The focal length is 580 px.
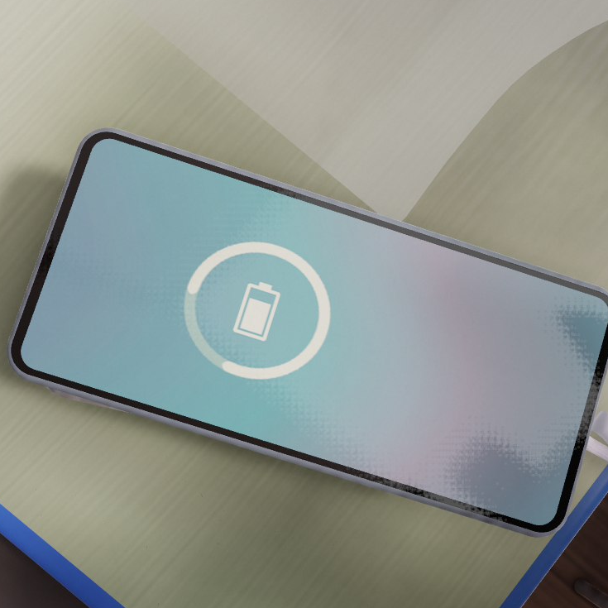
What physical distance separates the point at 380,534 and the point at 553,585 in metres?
0.88

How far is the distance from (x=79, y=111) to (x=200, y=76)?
0.147ft

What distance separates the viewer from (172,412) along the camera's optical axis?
0.508 feet

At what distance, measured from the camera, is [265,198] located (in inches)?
6.30

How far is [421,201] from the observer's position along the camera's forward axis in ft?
0.70

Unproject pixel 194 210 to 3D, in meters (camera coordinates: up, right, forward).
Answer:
(0.025, -0.030, 0.159)

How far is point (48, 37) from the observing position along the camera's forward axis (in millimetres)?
210

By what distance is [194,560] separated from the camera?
0.20m

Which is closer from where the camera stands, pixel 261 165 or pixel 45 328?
pixel 45 328

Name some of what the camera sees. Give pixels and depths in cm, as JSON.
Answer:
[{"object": "phone", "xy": [193, 236], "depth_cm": 15.8}]

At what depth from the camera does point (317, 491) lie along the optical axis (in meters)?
0.20

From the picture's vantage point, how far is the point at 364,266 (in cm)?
16.0

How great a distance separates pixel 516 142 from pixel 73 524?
0.21 metres

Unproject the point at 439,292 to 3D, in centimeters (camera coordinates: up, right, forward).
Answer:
(0.3, 3.7, 16.1)

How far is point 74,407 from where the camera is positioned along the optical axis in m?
0.20

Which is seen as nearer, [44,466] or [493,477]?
[493,477]

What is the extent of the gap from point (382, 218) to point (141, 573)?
0.14 metres

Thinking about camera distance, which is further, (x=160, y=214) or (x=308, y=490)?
(x=308, y=490)
